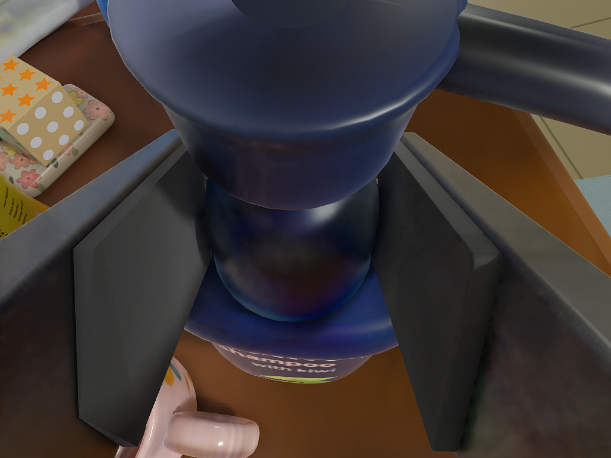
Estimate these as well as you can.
the small patterned cube at (42, 114) z distance from camera:
13 inches
the point at (285, 330) z distance from camera:
4 inches
the point at (214, 282) range from camera:
4 inches
